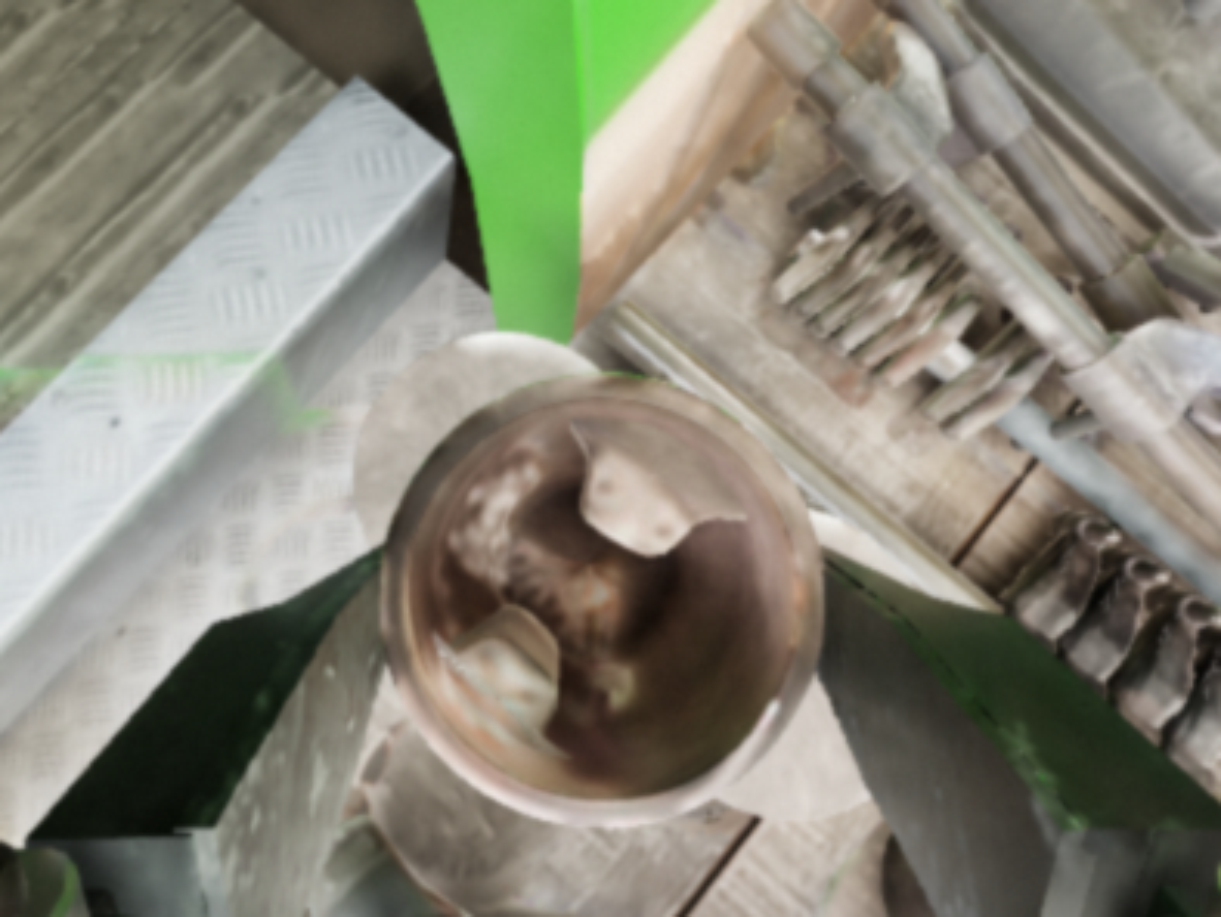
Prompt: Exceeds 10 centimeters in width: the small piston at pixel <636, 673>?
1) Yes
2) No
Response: 2

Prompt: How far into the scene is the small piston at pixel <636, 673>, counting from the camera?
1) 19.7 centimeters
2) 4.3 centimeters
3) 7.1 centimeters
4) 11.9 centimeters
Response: 4

